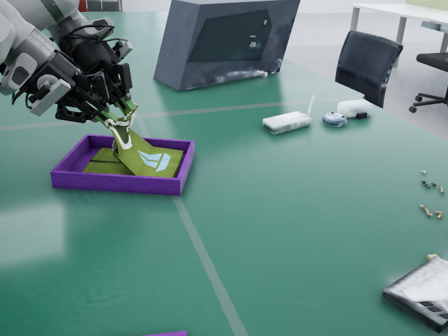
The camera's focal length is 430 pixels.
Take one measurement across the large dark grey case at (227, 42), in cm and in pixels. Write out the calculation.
Actual size ~ 53.1 cm
Edge pixels: (161, 45), (288, 40)
Size in pixels = sqrt((288 - 161)**2 + (45 - 40)**2) = 127 px
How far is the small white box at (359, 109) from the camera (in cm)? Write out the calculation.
Actual size ~ 11.7 cm
Edge pixels: (337, 109), (372, 109)
Size in pixels = 372 - 337 = 35 px
Depth = focal length * actual size / size in pixels = 430 * 11.7 / 35 = 143.7 cm
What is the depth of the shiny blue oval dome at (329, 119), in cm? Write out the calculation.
Actual size ~ 7.4 cm
Edge pixels: (321, 119), (345, 119)
Size in pixels = 345 - 321 = 24 px
Depth = focal length * actual size / size in pixels = 430 * 7.4 / 24 = 132.6 cm
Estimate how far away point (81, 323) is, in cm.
61.3
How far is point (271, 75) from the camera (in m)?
1.814
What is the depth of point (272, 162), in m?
1.093
